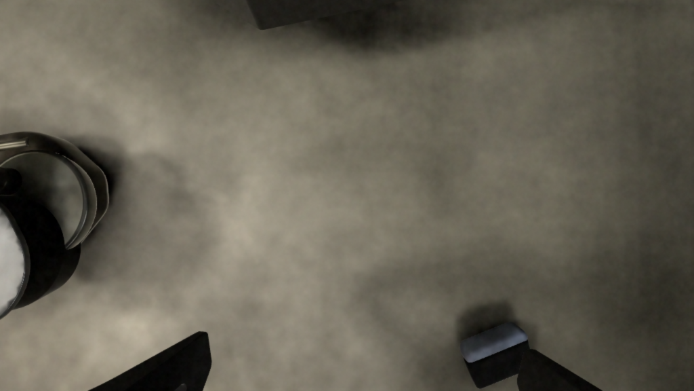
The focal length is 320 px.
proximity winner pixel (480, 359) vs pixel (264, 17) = pixel (264, 17)
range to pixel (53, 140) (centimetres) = 14.6
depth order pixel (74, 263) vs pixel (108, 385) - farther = pixel (74, 263)
